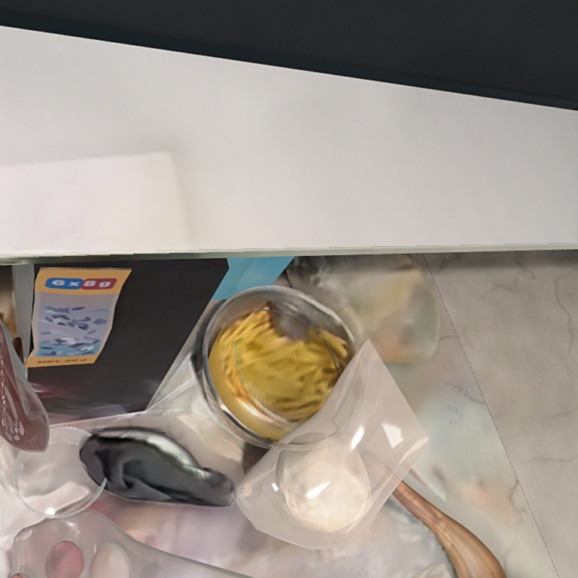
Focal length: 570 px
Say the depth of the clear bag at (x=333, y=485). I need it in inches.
Depth: 22 in.
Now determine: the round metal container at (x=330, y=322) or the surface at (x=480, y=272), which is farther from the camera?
The surface at (x=480, y=272), it's more distant.
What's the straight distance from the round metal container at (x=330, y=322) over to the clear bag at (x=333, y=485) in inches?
~8 in
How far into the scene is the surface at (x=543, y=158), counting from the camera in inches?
Estimated at 24 in.
